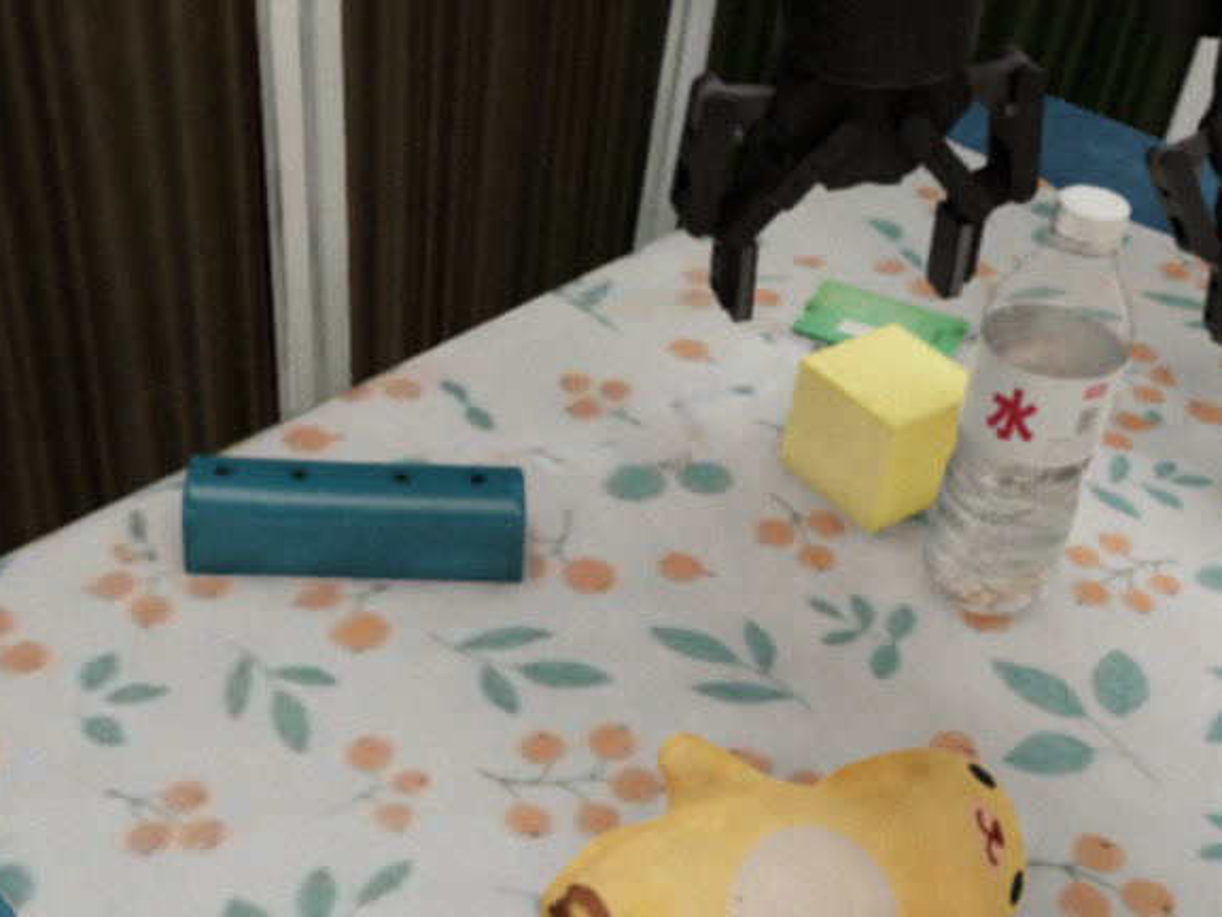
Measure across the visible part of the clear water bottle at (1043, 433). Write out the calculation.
Real span: about 6.4 cm
Opposite edges: (959, 412), (1098, 447)
Span in pixels = sqrt((1098 - 959)^2 + (447 - 412)^2) = 143 px
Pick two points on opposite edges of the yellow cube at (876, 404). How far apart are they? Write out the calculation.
Real span: about 11.3 cm
Opposite edges: (852, 519), (894, 322)
Span in pixels = sqrt((894 - 852)^2 + (519 - 322)^2) = 201 px
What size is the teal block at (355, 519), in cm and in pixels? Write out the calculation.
Real span: about 16.5 cm
Opposite edges: (182, 514), (525, 524)
Span in pixels = sqrt((525 - 182)^2 + (524 - 514)^2) = 343 px
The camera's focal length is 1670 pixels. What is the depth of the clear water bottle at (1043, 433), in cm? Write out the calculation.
Depth = focal length * real span / span in pixels = 1670 * 6.4 / 143 = 74.7 cm
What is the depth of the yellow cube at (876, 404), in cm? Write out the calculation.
Depth = focal length * real span / span in pixels = 1670 * 11.3 / 201 = 93.9 cm
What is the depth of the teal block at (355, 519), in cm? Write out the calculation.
Depth = focal length * real span / span in pixels = 1670 * 16.5 / 343 = 80.3 cm
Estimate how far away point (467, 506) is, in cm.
81.4
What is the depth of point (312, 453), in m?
0.902
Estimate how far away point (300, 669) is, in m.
0.773
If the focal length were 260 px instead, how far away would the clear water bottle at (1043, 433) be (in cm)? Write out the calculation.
Depth = focal length * real span / span in pixels = 260 * 6.4 / 143 = 11.6 cm
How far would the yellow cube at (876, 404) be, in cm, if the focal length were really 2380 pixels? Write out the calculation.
Depth = focal length * real span / span in pixels = 2380 * 11.3 / 201 = 133.8 cm
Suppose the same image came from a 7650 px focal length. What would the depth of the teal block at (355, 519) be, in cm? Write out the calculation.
Depth = focal length * real span / span in pixels = 7650 * 16.5 / 343 = 368.0 cm
